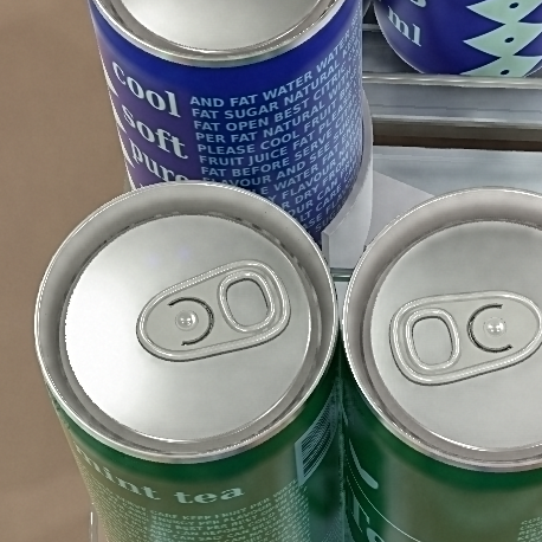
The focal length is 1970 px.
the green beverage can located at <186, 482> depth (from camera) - 33.5 cm
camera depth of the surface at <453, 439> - 32.9 cm
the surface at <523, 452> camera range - 32.9 cm
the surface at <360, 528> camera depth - 39.6 cm
